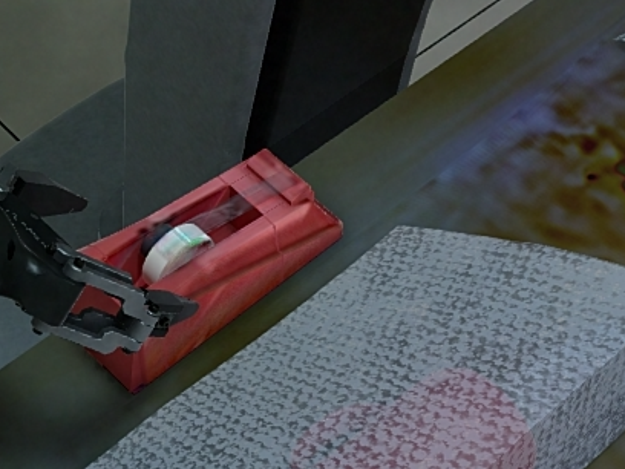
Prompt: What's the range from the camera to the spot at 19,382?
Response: 946 mm

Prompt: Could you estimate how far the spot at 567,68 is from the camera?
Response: 1095 mm

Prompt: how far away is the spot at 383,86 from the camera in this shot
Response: 1320 mm

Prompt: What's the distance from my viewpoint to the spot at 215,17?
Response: 1121 mm

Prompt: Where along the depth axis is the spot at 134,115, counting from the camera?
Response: 1318 mm

